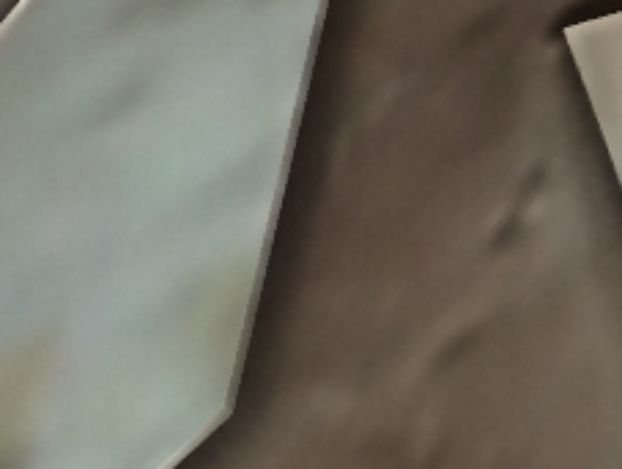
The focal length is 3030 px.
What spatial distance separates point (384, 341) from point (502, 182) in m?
0.039

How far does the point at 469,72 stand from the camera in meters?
0.608

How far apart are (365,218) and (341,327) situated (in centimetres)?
2.4

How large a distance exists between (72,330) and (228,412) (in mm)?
44

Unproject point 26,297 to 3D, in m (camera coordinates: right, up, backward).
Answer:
(-0.058, -0.013, -0.621)

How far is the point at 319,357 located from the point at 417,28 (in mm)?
73

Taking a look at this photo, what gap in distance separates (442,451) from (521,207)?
5.2cm

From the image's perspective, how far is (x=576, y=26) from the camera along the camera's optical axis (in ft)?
1.955

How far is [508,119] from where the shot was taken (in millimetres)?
599

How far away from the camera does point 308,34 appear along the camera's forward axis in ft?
2.024

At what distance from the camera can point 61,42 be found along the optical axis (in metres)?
0.649

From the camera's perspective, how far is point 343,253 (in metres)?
0.602

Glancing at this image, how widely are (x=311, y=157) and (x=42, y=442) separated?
0.079 m

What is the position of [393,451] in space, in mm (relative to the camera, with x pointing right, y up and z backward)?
(16, -41, -576)

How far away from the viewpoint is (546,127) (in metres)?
0.594

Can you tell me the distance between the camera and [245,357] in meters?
0.590

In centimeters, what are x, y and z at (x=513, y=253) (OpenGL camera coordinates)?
(3.9, -0.4, -58.4)

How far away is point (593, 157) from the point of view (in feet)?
1.921
